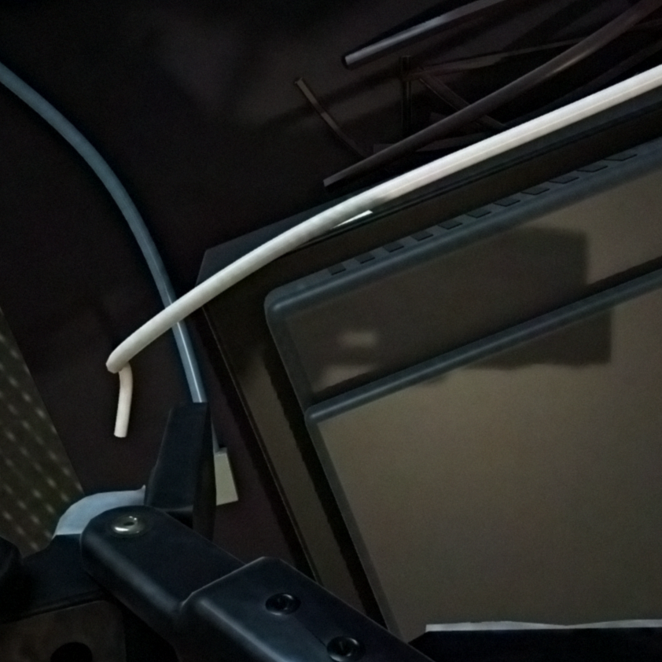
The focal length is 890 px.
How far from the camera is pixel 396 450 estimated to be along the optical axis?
0.221 m

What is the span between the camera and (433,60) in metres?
0.343

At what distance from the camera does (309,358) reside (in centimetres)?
22.5

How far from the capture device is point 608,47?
349 millimetres

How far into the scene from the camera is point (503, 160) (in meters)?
0.261

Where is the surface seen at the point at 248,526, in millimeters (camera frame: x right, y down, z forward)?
(-35, 82, 375)

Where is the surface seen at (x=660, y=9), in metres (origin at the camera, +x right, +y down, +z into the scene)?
(0.128, -0.125, 0.348)

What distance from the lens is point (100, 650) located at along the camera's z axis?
0.109m

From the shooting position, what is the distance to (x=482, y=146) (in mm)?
239

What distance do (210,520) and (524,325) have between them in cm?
10.5

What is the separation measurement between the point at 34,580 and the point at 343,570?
0.577 feet

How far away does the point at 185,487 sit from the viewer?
12.5 centimetres

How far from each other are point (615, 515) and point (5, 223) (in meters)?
0.242

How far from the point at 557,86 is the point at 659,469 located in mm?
178

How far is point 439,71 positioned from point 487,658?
27.9 cm

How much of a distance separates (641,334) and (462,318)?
4.3 centimetres

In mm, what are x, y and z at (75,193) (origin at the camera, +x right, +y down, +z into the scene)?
(-99, -53, 339)

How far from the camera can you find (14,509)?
109.1 centimetres
